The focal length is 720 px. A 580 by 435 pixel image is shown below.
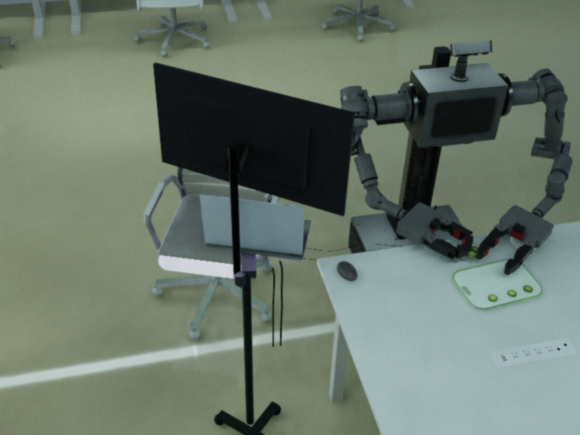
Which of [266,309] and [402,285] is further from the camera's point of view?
[266,309]

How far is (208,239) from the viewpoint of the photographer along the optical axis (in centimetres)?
248.6

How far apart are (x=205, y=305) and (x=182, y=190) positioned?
0.579 metres

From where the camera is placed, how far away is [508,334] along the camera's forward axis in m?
2.448

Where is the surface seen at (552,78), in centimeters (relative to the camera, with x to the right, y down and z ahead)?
(102.9, -54.4, 280.6)

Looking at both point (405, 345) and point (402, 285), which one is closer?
point (405, 345)

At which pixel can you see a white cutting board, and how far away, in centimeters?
(490, 273), 267.0 centimeters

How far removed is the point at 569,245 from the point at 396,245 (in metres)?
0.794

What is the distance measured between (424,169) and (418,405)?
129.9 cm

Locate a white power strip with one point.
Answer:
(563, 344)

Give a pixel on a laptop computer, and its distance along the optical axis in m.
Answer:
(264,222), 2.377 m

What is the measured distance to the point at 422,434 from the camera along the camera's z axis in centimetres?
213.8

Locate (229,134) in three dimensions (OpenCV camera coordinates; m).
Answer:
(-0.188, -0.259, 2.242)

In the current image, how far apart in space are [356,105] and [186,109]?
0.677m

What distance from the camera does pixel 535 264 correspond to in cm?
272.3

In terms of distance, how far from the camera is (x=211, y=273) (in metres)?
3.191

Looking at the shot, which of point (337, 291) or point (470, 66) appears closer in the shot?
point (337, 291)

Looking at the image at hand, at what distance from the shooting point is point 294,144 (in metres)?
2.156

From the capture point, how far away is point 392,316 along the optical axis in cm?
250.2

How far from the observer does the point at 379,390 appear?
2260mm
